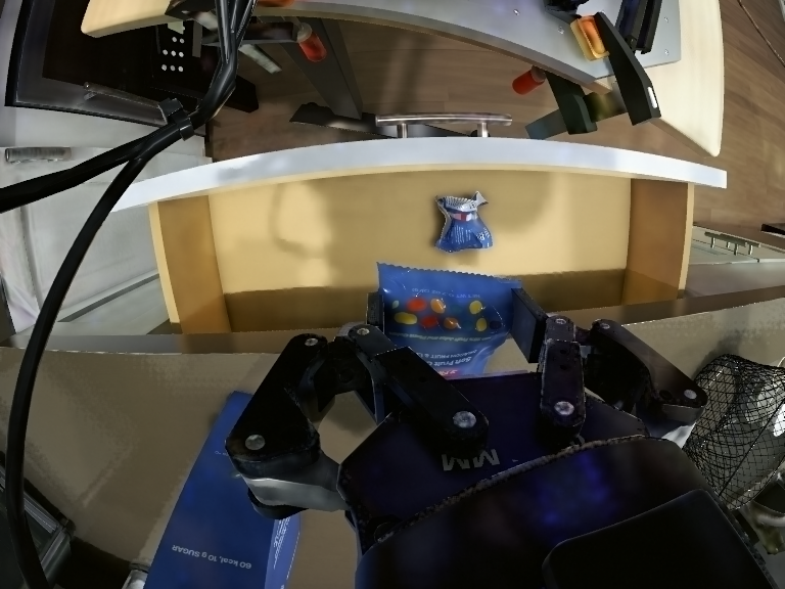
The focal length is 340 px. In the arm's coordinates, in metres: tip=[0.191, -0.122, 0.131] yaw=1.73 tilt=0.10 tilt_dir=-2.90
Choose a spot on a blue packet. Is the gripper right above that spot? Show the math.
Blue packet: pixel (457, 238)
Spot straight below the gripper: (412, 239)
Gap right in the image: about 0.048 m
Gap up in the image: about 0.002 m
Image right, in the arm's axes = (cos(yaw), sin(yaw)) = (cos(1.73), sin(1.73)) = (-0.159, 0.987)
Image up, in the arm's axes = (-sin(yaw), cos(yaw)) = (-0.987, -0.159)
Move = gap right * image right + gap up * image up = 0.048 * (-0.159, 0.987) + 0.002 * (-0.987, -0.159) = (-0.010, 0.047) m
Goal = tip + move = (0.191, -0.122) + (-0.010, 0.047) = (0.181, -0.075) m
Distance to move = sqrt((-0.010)^2 + 0.047^2) = 0.048 m
Lined up (within 0.02 m)? 0.048 >= 0.02, so no
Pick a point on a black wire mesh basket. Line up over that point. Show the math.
Black wire mesh basket: pixel (737, 370)
Spot straight below the gripper: (412, 239)
Gap right in the image: about 0.371 m
Gap up in the image: about -0.112 m
Image right, in the arm's axes = (cos(yaw), sin(yaw)) = (cos(1.73), sin(1.73)) = (-0.159, 0.987)
Image up, in the arm's axes = (-sin(yaw), cos(yaw)) = (-0.987, -0.159)
Move = gap right * image right + gap up * image up = 0.371 * (-0.159, 0.987) + (-0.112) * (-0.987, -0.159) = (0.052, 0.384) m
Goal = tip + move = (0.191, -0.122) + (0.052, 0.384) = (0.243, 0.262) m
Distance to move = sqrt(0.052^2 + 0.384^2) = 0.388 m
Lined up already (within 0.02 m)? 0.388 >= 0.02, so no
